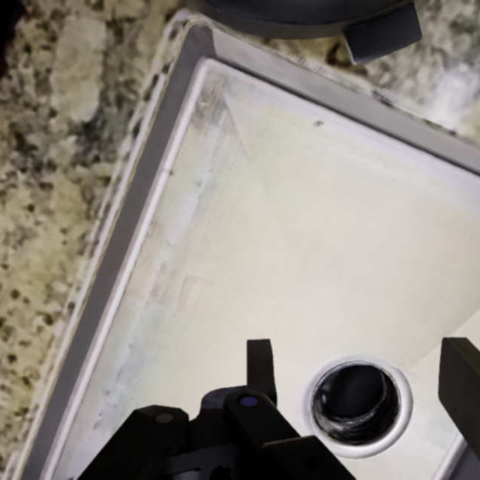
1. Lining up with pixel <79, 185> — what's the left/right and up/down move for the gripper, in inches?
Left: 5.4 inches, then up: 1.6 inches.
2. Lining up with pixel <148, 392> — what's the left/right and up/down move for the gripper, in inches?
Left: 5.2 inches, then down: 7.2 inches.
3. Pixel <73, 285>, left of the hand or right of it?
Left.
4. gripper pushed 15 inches where it points... still short of pixel <73, 285>?
No.
5. So how far away from us is pixel <79, 185> in this picture, in inches?
Approx. 12.9 inches.
